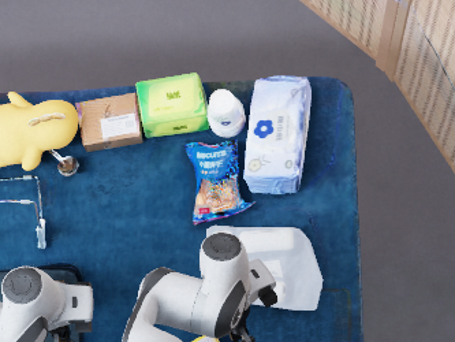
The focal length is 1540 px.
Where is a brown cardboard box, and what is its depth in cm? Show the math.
Location: (118, 118)
Endpoints: (106, 97), (114, 147)
Apparent size = √((114 - 106)² + (147 - 97)²) = 51 px
Physical size ≈ 10.4 cm
Distance from the camera = focal length · physical size / apparent size = 1540 · 10.4 / 51 = 314.0 cm
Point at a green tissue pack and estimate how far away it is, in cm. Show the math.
Location: (176, 110)
Endpoints: (140, 111), (206, 100)
Apparent size = √((206 - 140)² + (111 - 100)²) = 67 px
Physical size ≈ 13.5 cm
Distance from the camera = focal length · physical size / apparent size = 1540 · 13.5 / 67 = 310.3 cm
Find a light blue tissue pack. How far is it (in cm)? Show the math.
Location: (278, 164)
Endpoints: (270, 193), (283, 75)
Apparent size = √((283 - 270)² + (193 - 75)²) = 119 px
Physical size ≈ 24.1 cm
Distance from the camera = focal length · physical size / apparent size = 1540 · 24.1 / 119 = 311.9 cm
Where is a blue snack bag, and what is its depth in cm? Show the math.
Location: (217, 183)
Endpoints: (205, 143), (225, 217)
Apparent size = √((225 - 205)² + (217 - 143)²) = 77 px
Physical size ≈ 15.9 cm
Distance from the camera = focal length · physical size / apparent size = 1540 · 15.9 / 77 = 318.0 cm
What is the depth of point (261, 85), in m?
3.105
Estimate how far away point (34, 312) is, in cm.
268.4
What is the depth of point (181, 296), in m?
2.692
